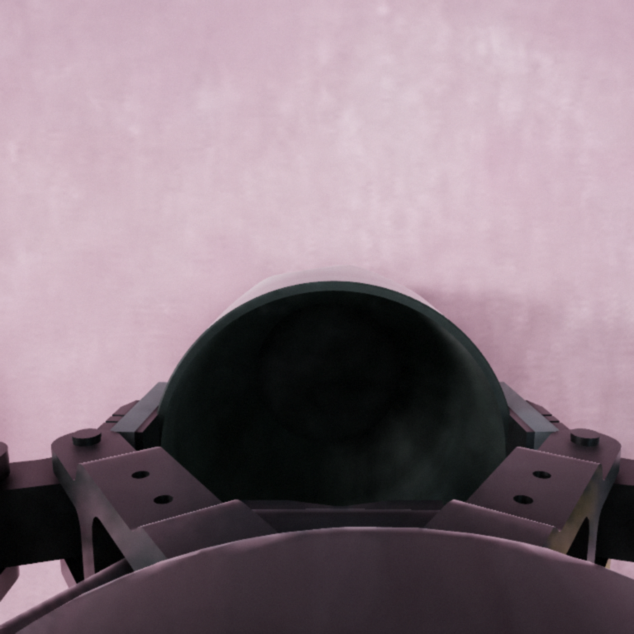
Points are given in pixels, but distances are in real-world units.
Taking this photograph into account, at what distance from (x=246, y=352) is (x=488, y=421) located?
7.6 centimetres

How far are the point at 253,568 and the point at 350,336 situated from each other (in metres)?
0.16

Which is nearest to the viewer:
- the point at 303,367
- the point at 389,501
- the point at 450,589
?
the point at 450,589

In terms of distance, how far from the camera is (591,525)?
9.6 centimetres

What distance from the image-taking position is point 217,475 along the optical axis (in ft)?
0.56

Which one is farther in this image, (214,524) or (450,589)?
(214,524)

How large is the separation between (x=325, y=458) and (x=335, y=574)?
170 millimetres

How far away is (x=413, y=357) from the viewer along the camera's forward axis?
19.2 cm

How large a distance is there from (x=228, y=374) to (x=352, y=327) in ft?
0.13

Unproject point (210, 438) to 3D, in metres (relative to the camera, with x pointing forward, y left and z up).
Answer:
(0.174, 0.028, -0.032)

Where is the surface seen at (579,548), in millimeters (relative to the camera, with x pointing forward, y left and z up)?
(96, -38, -34)

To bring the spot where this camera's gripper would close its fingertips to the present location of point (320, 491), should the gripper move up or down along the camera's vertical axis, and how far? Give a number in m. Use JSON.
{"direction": "down", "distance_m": 0.025}

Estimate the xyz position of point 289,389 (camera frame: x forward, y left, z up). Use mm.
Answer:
(201, 8, -22)

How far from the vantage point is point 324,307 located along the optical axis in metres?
0.20

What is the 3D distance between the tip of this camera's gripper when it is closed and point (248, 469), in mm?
36

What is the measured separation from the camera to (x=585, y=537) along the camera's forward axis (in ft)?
0.31

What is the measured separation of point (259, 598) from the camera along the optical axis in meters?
0.03

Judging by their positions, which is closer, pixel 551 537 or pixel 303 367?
pixel 551 537

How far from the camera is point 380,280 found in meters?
0.14

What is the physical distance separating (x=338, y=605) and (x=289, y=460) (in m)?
0.17

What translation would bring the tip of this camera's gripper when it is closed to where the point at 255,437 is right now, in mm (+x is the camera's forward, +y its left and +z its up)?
(29, 22, -10)

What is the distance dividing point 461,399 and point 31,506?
0.10 meters

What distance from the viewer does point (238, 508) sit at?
0.08 metres

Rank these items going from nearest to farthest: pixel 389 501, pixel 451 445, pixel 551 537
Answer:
1. pixel 551 537
2. pixel 389 501
3. pixel 451 445

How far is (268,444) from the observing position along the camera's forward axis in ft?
0.64

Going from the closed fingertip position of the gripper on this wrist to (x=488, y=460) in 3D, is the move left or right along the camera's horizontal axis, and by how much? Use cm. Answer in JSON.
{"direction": "right", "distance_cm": 3.5}

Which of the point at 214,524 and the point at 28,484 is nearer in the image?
the point at 214,524
